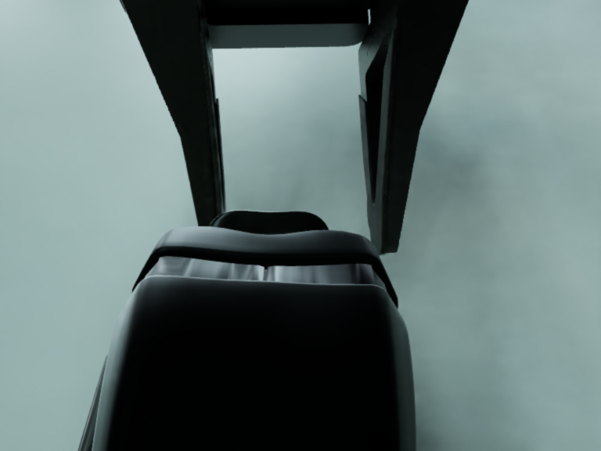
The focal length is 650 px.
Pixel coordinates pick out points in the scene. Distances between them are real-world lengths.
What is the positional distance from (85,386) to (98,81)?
0.181 meters

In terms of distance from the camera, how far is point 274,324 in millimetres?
84

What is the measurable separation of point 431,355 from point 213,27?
121 millimetres

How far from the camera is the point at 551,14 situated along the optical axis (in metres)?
0.410

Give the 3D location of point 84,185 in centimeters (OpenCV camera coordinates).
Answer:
(-8.2, -1.5, 24.6)

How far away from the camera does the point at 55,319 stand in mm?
194

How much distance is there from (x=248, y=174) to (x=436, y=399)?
0.391 feet

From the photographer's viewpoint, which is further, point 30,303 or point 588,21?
point 588,21

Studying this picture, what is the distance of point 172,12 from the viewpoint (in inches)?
6.19

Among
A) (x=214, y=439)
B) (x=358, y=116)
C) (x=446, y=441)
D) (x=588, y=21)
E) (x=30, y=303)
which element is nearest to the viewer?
(x=214, y=439)

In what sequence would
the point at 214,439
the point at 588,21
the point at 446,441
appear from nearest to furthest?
the point at 214,439 < the point at 446,441 < the point at 588,21

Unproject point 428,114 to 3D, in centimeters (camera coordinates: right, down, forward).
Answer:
(6.0, -5.2, 30.2)

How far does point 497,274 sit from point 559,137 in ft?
0.344

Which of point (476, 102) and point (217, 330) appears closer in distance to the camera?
point (217, 330)

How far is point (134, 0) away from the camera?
156 millimetres

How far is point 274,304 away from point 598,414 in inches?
5.14

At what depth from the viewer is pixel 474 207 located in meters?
0.248

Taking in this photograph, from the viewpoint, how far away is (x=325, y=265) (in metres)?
0.100

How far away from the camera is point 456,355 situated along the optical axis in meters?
0.191

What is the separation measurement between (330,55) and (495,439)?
0.233 metres

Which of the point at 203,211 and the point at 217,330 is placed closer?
the point at 217,330

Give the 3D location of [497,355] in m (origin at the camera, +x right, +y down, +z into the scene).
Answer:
(0.058, 0.039, 0.191)

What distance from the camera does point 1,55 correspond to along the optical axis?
327 mm
